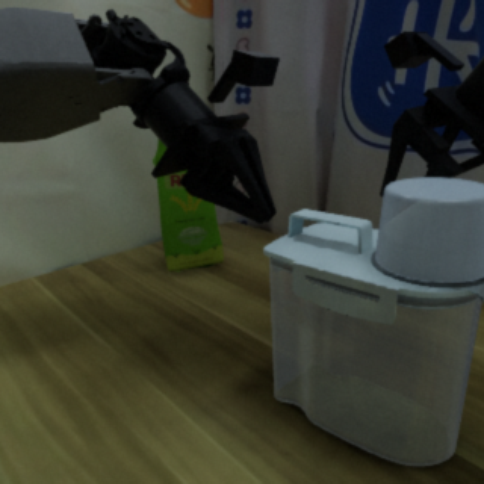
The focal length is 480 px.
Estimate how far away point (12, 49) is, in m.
0.412
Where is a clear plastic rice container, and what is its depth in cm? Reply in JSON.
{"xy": [422, 374], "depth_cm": 34.5}
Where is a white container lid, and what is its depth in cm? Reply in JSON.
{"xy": [325, 259], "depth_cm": 37.9}
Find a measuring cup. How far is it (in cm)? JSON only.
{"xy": [422, 230], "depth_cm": 31.8}
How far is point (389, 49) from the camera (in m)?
0.445
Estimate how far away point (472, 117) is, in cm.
39.4
